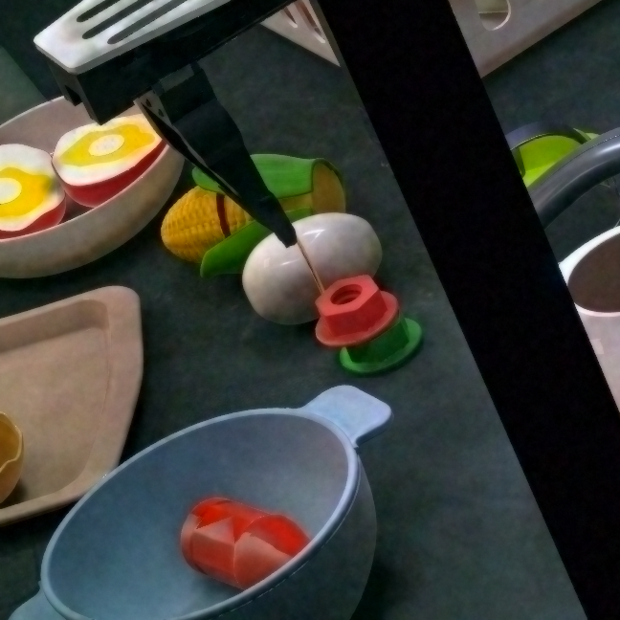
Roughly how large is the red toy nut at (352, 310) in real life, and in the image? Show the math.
True span ≈ 3.1 cm
Edges: (319, 318), (397, 301)
Span in pixels = √((397 − 319)² + (318 − 301)²) = 80 px
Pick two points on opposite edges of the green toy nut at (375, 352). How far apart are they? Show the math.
True span ≈ 3.4 cm
Edges: (348, 372), (417, 323)
Span in pixels = √((417 − 348)² + (372 − 323)²) = 85 px
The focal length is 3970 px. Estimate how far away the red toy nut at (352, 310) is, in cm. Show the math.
Depth = focal length × true span / span in pixels = 3970 × 3.1 / 80 = 153.8 cm
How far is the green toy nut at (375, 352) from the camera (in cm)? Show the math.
Depth = focal length × true span / span in pixels = 3970 × 3.4 / 85 = 158.8 cm
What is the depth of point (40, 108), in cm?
175.3
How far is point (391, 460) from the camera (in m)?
1.486
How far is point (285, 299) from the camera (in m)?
1.564
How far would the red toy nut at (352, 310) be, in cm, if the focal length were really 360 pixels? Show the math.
Depth = focal length × true span / span in pixels = 360 × 3.1 / 80 = 13.9 cm
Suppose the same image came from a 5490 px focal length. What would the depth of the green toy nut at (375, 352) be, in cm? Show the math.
Depth = focal length × true span / span in pixels = 5490 × 3.4 / 85 = 219.6 cm
